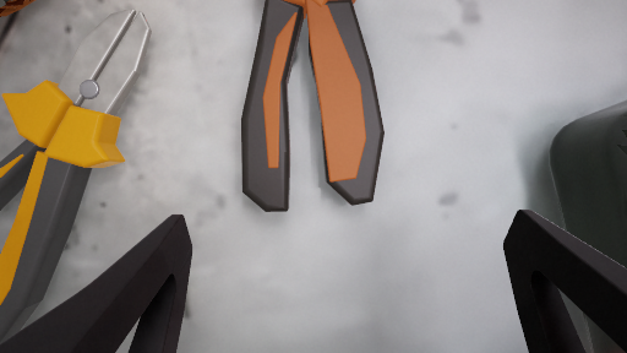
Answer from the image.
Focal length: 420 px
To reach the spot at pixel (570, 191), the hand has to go right.
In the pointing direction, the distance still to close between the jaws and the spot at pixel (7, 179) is 4.6 cm.
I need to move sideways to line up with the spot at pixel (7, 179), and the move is 12.5 cm left.
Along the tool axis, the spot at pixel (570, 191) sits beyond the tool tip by 4.5 cm.
